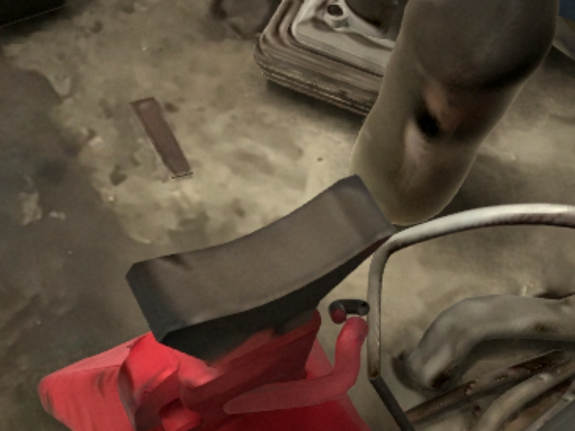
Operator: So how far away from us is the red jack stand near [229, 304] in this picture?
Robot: 239 mm
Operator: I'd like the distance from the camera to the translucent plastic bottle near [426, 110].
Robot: 458 mm
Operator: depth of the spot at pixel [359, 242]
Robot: 253 mm
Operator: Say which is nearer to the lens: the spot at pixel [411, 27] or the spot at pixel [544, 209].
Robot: The spot at pixel [544, 209]
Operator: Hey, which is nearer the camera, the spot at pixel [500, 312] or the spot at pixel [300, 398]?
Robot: The spot at pixel [300, 398]
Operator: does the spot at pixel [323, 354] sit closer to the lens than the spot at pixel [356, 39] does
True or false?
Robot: True
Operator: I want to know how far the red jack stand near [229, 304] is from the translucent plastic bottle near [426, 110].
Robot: 259 mm
